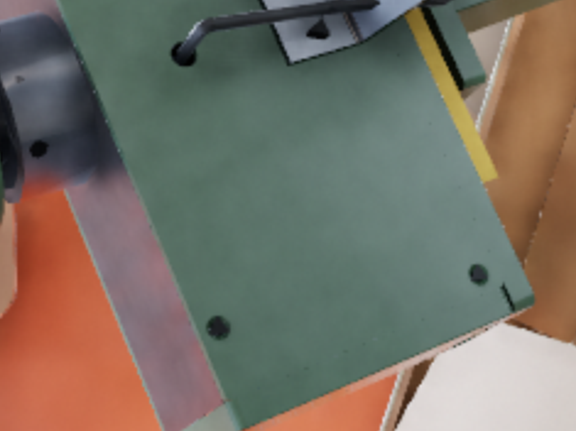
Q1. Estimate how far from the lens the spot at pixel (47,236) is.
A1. I'd estimate 48.3 cm.

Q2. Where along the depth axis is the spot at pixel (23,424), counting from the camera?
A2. Roughly 48.0 cm.

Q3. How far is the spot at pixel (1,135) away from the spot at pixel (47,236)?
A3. My estimate is 20.1 cm.

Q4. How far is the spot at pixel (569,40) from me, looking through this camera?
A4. Roughly 43.7 cm.

